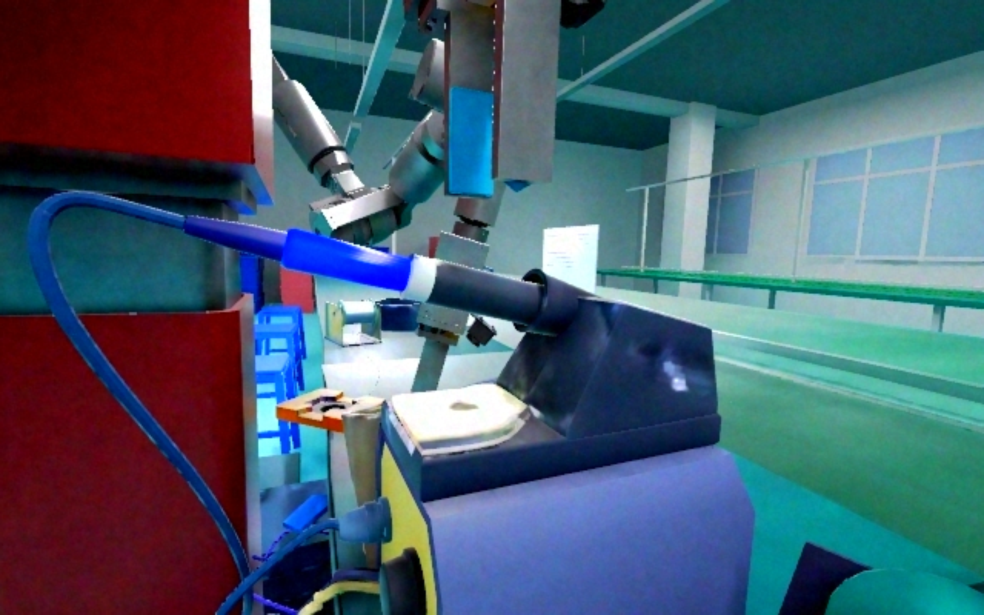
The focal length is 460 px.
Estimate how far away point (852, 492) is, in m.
0.372
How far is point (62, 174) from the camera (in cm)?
25.1
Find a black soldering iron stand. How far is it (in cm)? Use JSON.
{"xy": [644, 375], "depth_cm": 20.0}
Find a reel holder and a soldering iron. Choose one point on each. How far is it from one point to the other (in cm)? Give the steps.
Reel holder: pixel (362, 308), depth ~ 90.3 cm
Soldering iron: pixel (425, 272), depth ~ 17.7 cm
Difference across the image ~ 23.2 cm
Depth difference = 90.3 - 17.7 = 72.6 cm
Total distance = sqrt(difference across the image**2 + depth difference**2) = sqrt(23.2**2 + 72.6**2) = 76.2 cm
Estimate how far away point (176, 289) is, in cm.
28.9
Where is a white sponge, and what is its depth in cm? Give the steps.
Pixel: (451, 415)
Opposite edges: (403, 426), (530, 413)
Size in pixels = sqrt((530 - 403)**2 + (426 - 413)**2) = 128 px
Actual size ~ 5.5 cm
Depth = focal length * actual size / size in pixels = 460 * 5.5 / 128 = 19.8 cm
